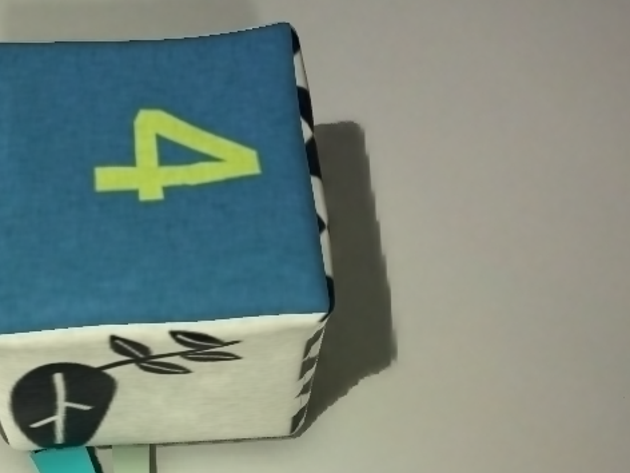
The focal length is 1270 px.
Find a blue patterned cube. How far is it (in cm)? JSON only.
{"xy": [142, 254], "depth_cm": 27.5}
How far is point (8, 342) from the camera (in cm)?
27.3
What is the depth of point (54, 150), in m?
0.289
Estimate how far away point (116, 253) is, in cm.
27.6
